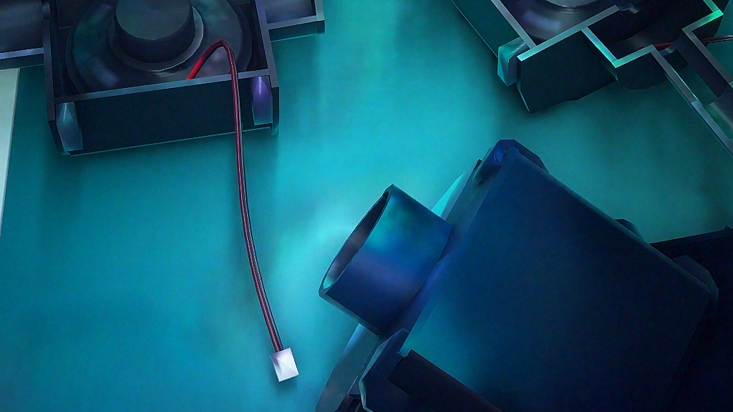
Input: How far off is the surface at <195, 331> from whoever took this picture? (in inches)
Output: Approximately 20.1in
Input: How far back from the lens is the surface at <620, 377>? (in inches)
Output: Approximately 17.3in
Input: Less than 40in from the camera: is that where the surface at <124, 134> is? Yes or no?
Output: Yes
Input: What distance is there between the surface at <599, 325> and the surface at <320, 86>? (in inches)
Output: Approximately 5.3in
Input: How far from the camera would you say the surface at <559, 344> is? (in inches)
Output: Approximately 17.2in
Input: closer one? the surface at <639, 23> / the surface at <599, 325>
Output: The surface at <599, 325>
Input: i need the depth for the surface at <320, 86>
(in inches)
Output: Approximately 21.6in
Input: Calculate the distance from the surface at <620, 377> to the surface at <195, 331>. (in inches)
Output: Approximately 4.6in
